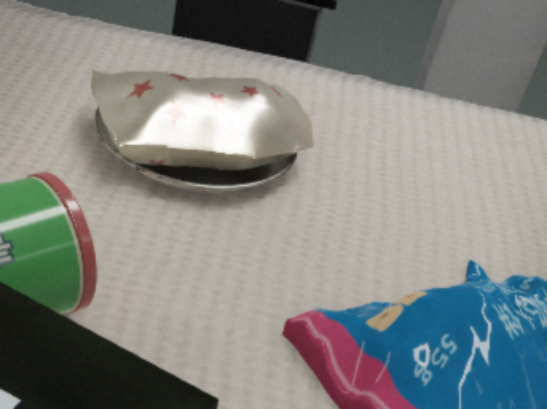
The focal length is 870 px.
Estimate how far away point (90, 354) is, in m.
0.312
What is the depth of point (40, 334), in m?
0.315
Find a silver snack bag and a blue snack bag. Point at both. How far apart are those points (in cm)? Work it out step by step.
Silver snack bag: at (257, 115), depth ≈ 56.7 cm
Blue snack bag: at (507, 349), depth ≈ 42.6 cm
Gap across the image ≈ 18.5 cm
Depth gap = 56.7 - 42.6 = 14.1 cm
Total distance = sqrt(gap across the image^2 + depth gap^2) = sqrt(18.5^2 + 14.1^2) = 23.3 cm
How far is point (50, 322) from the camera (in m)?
0.321
